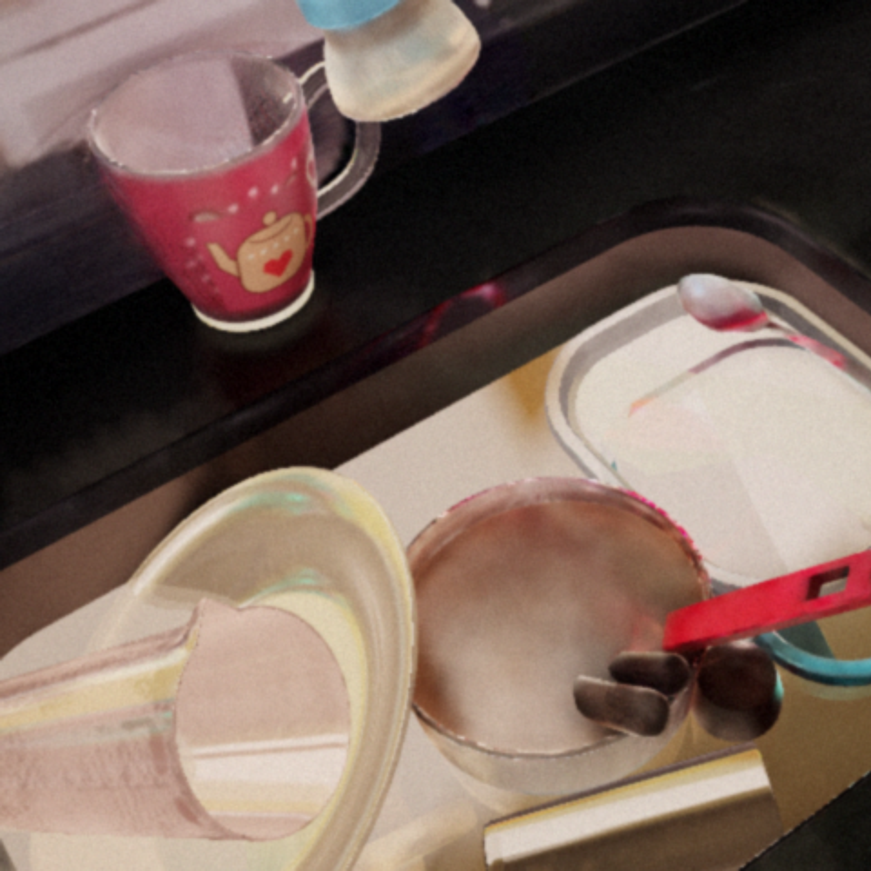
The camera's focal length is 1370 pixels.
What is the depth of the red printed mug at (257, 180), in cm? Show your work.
Actual size ≈ 10.6 cm
Opposite edges: (162, 60), (311, 248)
Size in the image = sqrt((311 - 162)^2 + (248 - 60)^2) = 240 px
Depth = focal length * actual size / size in the image = 1370 * 10.6 / 240 = 60.5 cm
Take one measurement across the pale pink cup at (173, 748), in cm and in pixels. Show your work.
Actual size ≈ 7.4 cm
Opposite edges: (170, 837), (179, 628)
Size in the image = sqrt((179 - 170)^2 + (837 - 628)^2) = 209 px
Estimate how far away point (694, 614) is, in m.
0.534
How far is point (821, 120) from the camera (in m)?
0.718
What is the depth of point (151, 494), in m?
0.608
